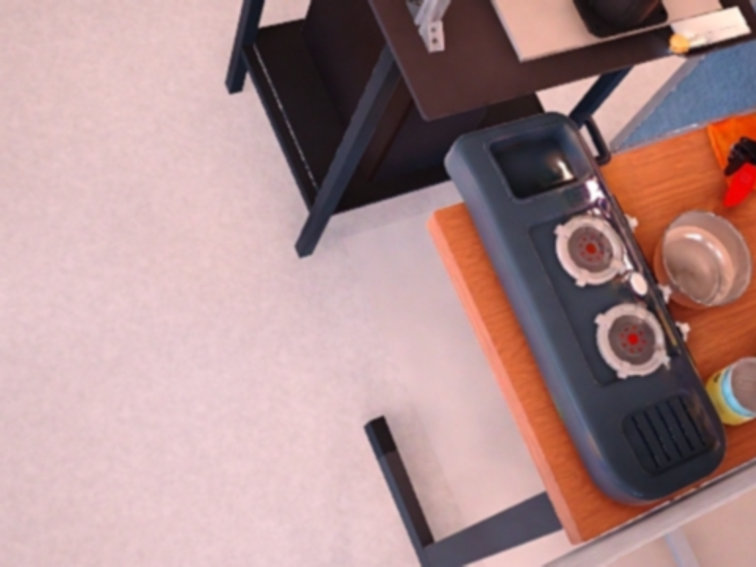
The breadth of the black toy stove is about 0.17 m.
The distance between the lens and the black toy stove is 1.27 m.
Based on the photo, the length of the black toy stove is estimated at 0.45 m.
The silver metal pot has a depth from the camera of 1.33 m.
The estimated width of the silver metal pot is 0.12 m.
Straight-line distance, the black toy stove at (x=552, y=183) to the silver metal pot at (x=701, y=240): 0.20 m.
